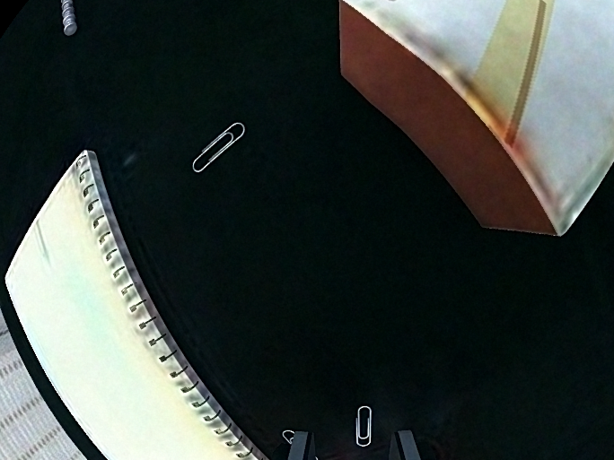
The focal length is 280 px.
| point 65,217 alignment move from the tool axis (centimeters) | left: 15, up: 10 |
| gripper-frame vertical shift to point 95,211 (centimeters) | up: 10 |
| point 95,211 L/R of the gripper | left |
